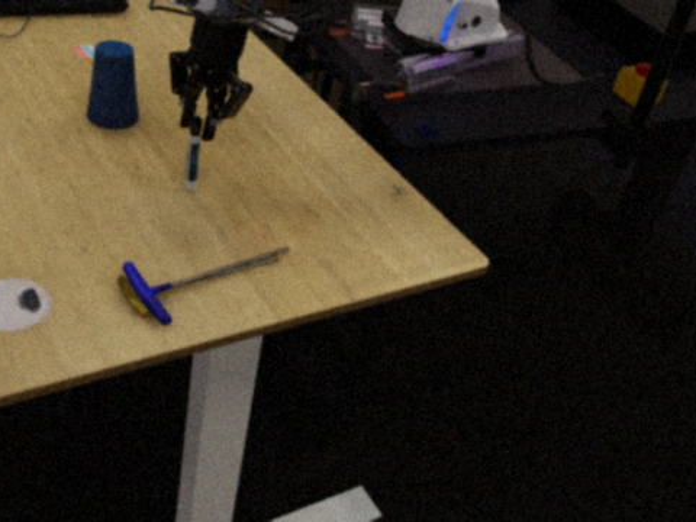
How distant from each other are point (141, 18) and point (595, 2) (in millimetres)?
1008

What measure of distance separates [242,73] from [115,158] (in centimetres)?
39.2

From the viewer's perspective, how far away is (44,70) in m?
1.563

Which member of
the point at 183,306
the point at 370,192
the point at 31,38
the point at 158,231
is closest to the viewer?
the point at 183,306

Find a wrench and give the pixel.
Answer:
[122, 283]

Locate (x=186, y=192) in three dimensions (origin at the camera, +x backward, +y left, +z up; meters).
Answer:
(-1.350, 0.243, 0.104)

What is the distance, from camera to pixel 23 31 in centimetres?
166.4

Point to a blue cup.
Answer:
[108, 83]

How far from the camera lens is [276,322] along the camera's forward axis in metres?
1.160

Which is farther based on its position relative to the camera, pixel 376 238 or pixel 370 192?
pixel 370 192

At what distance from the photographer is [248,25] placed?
1230mm

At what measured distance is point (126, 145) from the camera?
1421 millimetres

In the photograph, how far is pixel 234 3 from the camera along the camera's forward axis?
1.152 meters

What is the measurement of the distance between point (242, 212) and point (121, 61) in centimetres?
31.5

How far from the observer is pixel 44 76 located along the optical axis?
1.547 metres

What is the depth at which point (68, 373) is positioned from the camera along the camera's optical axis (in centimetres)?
102.6

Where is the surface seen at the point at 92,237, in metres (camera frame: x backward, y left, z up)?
(-1.227, 0.351, 0.033)

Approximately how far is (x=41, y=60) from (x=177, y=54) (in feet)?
1.449

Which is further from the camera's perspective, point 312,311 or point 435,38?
point 435,38
